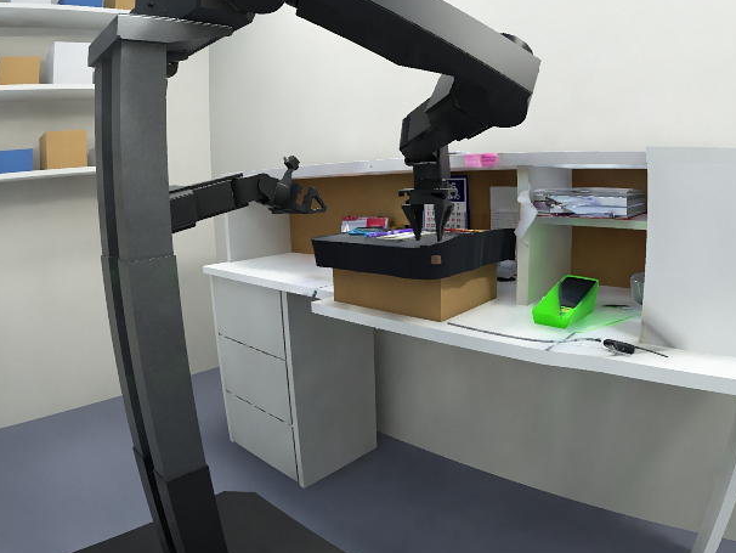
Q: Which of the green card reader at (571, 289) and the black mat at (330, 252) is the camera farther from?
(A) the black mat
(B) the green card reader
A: (A) the black mat
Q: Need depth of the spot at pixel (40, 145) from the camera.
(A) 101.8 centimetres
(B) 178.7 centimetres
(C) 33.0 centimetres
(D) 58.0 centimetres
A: (B) 178.7 centimetres
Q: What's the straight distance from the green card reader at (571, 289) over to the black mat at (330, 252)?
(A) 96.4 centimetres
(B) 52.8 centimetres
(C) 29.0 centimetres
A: (B) 52.8 centimetres
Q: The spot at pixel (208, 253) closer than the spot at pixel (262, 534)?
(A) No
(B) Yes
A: (A) No
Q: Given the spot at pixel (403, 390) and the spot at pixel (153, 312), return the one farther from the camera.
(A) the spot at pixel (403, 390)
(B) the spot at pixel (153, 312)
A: (A) the spot at pixel (403, 390)
